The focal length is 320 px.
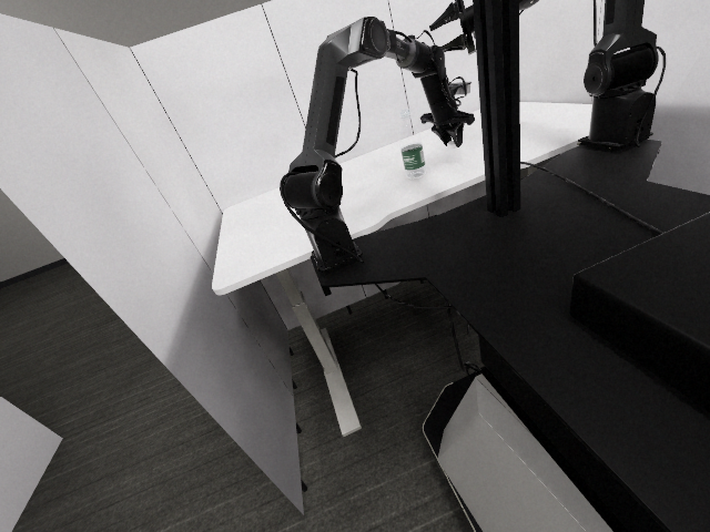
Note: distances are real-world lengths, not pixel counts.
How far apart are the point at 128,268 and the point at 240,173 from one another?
724mm

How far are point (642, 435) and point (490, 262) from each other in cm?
25.8

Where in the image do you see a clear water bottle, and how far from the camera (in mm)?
[407,146], 853 mm

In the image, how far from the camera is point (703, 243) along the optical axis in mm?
306

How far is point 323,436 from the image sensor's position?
1152mm

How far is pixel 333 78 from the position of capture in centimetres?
52.4

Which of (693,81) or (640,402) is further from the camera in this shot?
(693,81)

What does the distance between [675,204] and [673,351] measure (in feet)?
1.06

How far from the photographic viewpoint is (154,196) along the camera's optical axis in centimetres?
75.4

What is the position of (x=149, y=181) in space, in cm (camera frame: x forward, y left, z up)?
(75.6, 48.3, 19.9)

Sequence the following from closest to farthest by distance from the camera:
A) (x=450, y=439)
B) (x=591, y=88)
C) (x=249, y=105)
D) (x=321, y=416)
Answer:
(x=591, y=88)
(x=450, y=439)
(x=249, y=105)
(x=321, y=416)

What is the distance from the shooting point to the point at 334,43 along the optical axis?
20.52 inches

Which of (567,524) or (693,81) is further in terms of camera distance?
(693,81)

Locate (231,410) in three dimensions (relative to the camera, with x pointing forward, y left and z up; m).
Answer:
(0.725, 0.279, -0.326)

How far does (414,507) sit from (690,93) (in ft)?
4.20

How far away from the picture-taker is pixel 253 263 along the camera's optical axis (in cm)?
76.2

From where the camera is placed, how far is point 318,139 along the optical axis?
521 millimetres

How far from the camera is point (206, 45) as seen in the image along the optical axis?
995 millimetres
